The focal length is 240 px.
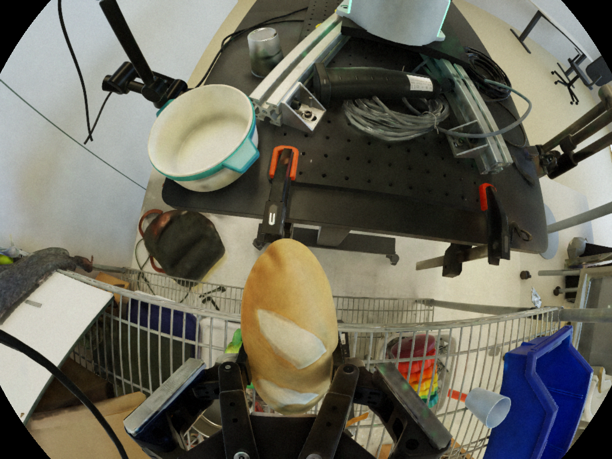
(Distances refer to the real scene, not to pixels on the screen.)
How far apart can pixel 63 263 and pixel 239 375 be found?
0.483m

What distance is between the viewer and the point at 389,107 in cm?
27.8

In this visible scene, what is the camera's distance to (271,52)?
0.866ft

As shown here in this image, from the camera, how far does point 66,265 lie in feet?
0.968

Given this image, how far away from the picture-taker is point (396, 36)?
0.792ft

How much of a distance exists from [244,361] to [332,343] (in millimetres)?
52

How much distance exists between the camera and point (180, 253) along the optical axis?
0.894 meters

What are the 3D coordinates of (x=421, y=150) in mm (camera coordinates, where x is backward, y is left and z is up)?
(-264, -145, 100)

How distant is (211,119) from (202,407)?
319mm

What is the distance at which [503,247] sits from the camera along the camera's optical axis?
20.1 cm

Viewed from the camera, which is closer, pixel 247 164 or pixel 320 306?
pixel 320 306

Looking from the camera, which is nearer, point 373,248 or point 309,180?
point 309,180

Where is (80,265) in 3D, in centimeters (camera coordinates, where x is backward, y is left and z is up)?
(-34.4, 48.8, -7.8)

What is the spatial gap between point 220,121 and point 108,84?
0.186 metres

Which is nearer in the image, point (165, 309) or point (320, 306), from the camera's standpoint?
point (320, 306)

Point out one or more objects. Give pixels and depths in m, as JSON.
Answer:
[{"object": "white round container", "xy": [219, 119], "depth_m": 0.283}, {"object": "black cylindrical handle", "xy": [395, 86], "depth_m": 0.250}, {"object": "bread loaf", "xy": [285, 277], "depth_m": 0.114}, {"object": "dark bag", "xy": [194, 250], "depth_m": 0.900}]

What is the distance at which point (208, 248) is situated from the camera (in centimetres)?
90.2

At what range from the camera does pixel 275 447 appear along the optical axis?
2.52 inches
